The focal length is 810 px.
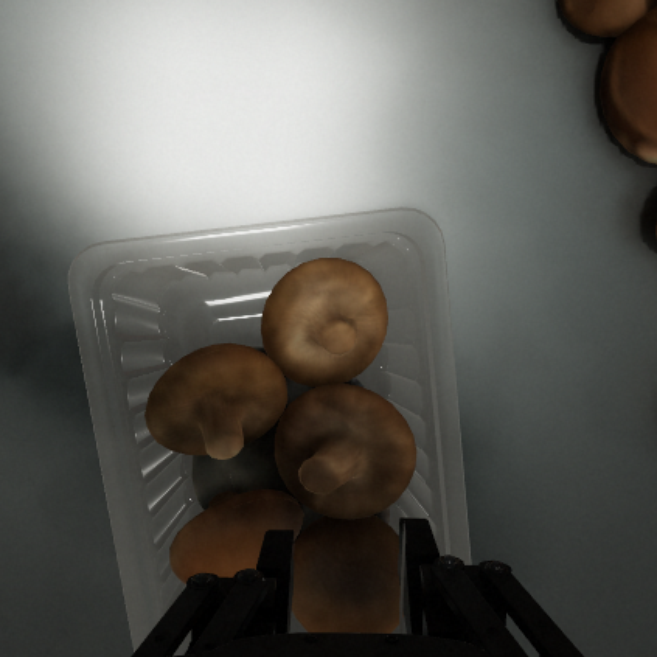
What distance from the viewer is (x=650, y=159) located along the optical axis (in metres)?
0.275

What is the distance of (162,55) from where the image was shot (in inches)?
10.94

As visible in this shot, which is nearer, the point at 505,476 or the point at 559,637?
the point at 559,637

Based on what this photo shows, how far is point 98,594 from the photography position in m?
0.319

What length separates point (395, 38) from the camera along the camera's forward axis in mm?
279

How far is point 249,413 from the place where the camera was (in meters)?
0.279

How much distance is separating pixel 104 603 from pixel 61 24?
0.709ft

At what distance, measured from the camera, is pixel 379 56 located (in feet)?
0.920

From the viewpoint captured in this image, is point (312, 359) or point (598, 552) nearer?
point (312, 359)

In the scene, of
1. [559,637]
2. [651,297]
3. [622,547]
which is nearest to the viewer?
[559,637]

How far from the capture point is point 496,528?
320 millimetres

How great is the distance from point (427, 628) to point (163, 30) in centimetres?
21.2

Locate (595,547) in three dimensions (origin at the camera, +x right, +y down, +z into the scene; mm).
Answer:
(107, 87, 323)

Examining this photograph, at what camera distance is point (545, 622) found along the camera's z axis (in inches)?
6.18

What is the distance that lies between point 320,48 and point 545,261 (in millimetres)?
111

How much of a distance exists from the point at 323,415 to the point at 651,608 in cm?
16.6

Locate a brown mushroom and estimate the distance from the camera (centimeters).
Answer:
(364,440), 27.9 centimeters

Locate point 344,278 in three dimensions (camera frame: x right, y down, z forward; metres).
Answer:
(0.005, -0.017, 0.269)
